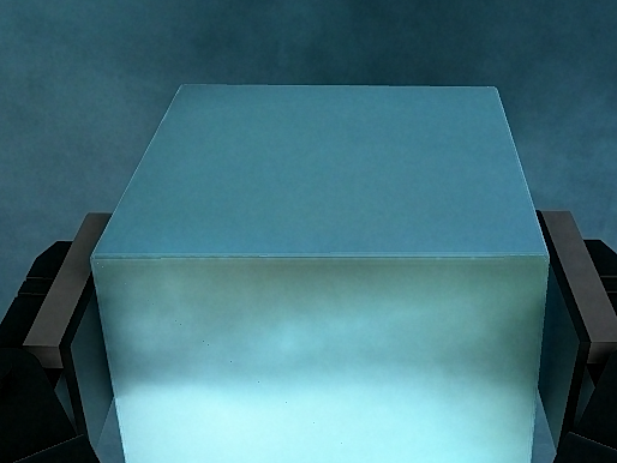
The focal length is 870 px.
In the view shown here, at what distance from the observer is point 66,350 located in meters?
0.120

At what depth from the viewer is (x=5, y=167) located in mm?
296

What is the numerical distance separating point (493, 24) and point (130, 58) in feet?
0.375

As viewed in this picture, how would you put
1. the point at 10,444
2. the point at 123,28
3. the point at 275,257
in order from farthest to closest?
the point at 123,28, the point at 275,257, the point at 10,444

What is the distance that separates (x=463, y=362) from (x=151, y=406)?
51 mm

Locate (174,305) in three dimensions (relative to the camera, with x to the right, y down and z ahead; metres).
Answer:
(-0.020, 0.011, 0.132)

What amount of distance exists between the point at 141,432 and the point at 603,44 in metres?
0.199

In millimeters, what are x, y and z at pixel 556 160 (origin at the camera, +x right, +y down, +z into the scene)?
(85, -24, 296)

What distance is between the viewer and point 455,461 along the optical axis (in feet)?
0.481

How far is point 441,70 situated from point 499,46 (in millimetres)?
20

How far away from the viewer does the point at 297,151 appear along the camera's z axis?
15.7cm

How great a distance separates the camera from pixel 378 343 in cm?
13.5

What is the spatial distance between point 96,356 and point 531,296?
66 mm

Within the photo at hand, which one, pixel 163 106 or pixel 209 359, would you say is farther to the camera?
pixel 163 106

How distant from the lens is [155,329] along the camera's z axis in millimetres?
134

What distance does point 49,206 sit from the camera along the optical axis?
30.5 cm

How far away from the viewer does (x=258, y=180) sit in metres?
0.147

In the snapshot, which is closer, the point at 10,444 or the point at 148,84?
the point at 10,444

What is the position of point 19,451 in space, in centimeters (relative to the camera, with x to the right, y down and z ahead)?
(-3.4, 2.6, 10.3)

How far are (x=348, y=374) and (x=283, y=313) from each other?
15 millimetres

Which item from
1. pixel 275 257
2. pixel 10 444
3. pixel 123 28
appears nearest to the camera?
pixel 10 444

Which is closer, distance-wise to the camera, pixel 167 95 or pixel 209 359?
pixel 209 359

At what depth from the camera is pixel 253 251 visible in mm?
128
